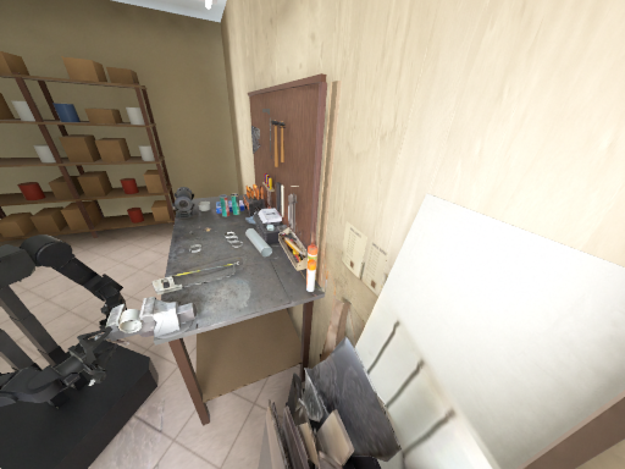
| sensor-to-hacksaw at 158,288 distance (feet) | 3.7 |
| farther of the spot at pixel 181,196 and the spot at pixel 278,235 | spot at pixel 181,196 |
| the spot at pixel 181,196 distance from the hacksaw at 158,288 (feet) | 3.2 |
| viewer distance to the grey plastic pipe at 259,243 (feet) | 4.8 |
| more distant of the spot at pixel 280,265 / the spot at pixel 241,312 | spot at pixel 280,265 |
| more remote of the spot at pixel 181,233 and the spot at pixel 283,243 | spot at pixel 181,233 |
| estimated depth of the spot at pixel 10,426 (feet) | 3.7 |
